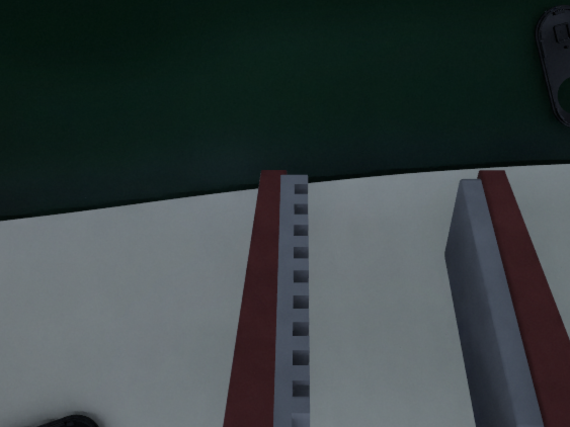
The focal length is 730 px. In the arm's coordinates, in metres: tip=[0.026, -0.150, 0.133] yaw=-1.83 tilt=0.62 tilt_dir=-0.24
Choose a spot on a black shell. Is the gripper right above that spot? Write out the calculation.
Black shell: at (562, 46)
Going straight down, the gripper lands at: (350, 156)
Offset right in the image ~ 0.055 m
Offset up in the image ~ 0.029 m
Image right, in the arm's axes = (cos(yaw), sin(yaw)) = (cos(-1.83), sin(-1.83)) = (-0.256, -0.967)
Image up, in the arm's axes = (-sin(yaw), cos(yaw)) = (0.967, -0.256)
Move = offset right * image right + offset up * image up = 0.055 * (-0.256, -0.967) + 0.029 * (0.967, -0.256) = (0.014, -0.061) m
Target = tip + move = (0.026, -0.150) + (0.014, -0.061) = (0.040, -0.211) m
Length of the move = sqrt(0.014**2 + (-0.061)**2) = 0.063 m
Lined up (within 0.02 m)? 0.063 >= 0.02, so no
